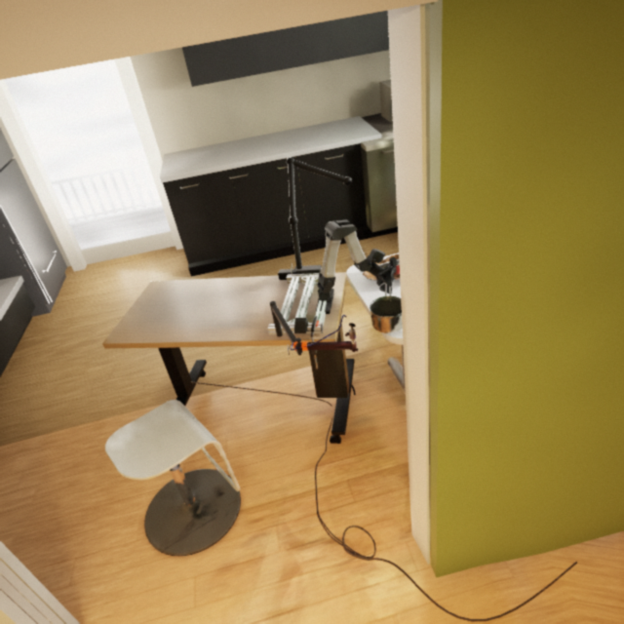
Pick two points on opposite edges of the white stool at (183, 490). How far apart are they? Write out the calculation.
Actual size ≈ 68.9 cm
Endpoints: (146, 413), (210, 546)
Size in pixels = √((210 − 146)² + (546 − 413)²) = 148 px
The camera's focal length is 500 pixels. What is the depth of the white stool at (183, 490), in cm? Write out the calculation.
Distance from the camera = focal length × actual size ÷ size in pixels = 500 × 68.9 ÷ 148 = 232.8 cm
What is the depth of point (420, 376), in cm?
153.3
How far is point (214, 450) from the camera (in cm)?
280.6
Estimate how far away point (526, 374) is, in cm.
148.8
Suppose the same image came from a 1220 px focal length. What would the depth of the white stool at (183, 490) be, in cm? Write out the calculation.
Distance from the camera = focal length × actual size ÷ size in pixels = 1220 × 68.9 ÷ 148 = 568.0 cm
